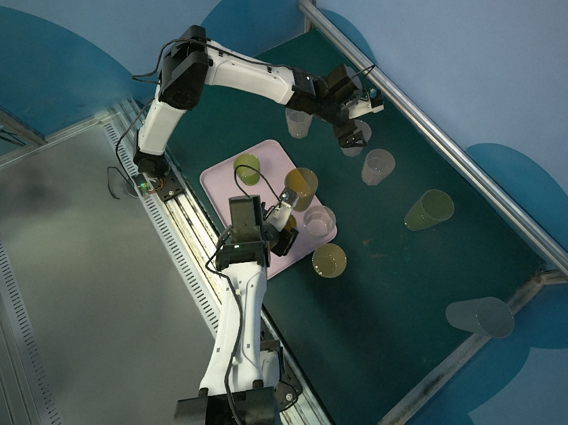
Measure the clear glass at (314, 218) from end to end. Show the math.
True span: about 8.8 cm
Opposite edges: (306, 210), (329, 233)
Apparent span = sqrt((329 - 306)^2 + (233 - 210)^2) = 33 px
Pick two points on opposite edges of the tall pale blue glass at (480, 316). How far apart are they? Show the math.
True span: about 8.6 cm
Opposite edges: (476, 333), (485, 297)
Apparent span = sqrt((485 - 476)^2 + (333 - 297)^2) = 37 px
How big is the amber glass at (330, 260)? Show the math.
True span: about 8.5 cm
Opposite edges: (312, 260), (346, 260)
Apparent span = 346 - 312 = 34 px
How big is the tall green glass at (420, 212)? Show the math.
True span: about 14.2 cm
Opposite edges: (404, 221), (450, 198)
Apparent span = sqrt((450 - 404)^2 + (221 - 198)^2) = 51 px
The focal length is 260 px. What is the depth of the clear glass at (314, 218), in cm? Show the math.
Distance from the camera = focal length * true span / apparent span = 260 * 8.8 / 33 = 69.3 cm
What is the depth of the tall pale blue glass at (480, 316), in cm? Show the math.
Distance from the camera = focal length * true span / apparent span = 260 * 8.6 / 37 = 60.4 cm
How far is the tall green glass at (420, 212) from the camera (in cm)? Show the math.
Distance from the camera = focal length * true span / apparent span = 260 * 14.2 / 51 = 72.4 cm
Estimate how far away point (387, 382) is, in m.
0.64
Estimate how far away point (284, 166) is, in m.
0.83
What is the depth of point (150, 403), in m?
0.60
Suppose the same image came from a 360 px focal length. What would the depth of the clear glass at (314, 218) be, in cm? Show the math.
Distance from the camera = focal length * true span / apparent span = 360 * 8.8 / 33 = 96.0 cm
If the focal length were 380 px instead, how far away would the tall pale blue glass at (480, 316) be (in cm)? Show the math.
Distance from the camera = focal length * true span / apparent span = 380 * 8.6 / 37 = 88.3 cm
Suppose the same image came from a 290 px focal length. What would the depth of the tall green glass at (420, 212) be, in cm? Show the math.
Distance from the camera = focal length * true span / apparent span = 290 * 14.2 / 51 = 80.7 cm
